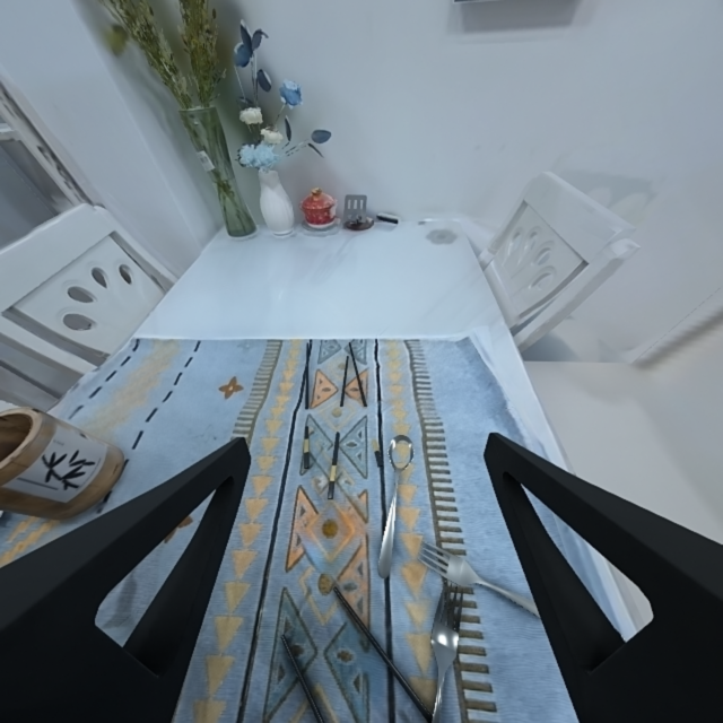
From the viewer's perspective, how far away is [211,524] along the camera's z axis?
0.088m

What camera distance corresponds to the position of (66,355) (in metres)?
0.510

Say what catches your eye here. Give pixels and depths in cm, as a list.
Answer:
- brown utensil cup (75,472): 30.4 cm
- silver spoon (382,560): 28.5 cm
- white chair (40,272): 49.4 cm
- black chopstick (363,627): 25.2 cm
- silver fork (462,578): 27.3 cm
- green glass vase (217,157): 68.1 cm

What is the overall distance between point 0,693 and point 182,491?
0.118ft

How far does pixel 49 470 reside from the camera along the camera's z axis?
0.280 m

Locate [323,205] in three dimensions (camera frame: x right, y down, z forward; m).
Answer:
(-0.112, -0.461, 0.768)

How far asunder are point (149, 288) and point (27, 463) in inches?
22.87

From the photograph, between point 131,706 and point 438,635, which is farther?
point 438,635

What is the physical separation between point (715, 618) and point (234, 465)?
0.384 ft

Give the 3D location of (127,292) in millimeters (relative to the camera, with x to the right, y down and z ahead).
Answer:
(-584, -173, 648)

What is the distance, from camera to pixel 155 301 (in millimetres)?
705

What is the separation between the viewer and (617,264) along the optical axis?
43.3 centimetres

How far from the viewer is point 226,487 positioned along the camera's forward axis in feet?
0.315

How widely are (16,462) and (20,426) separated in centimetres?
8.7

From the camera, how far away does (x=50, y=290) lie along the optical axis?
51.3 cm

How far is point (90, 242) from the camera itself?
584 millimetres

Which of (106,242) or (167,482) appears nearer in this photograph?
(167,482)

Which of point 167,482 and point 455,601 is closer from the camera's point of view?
point 167,482
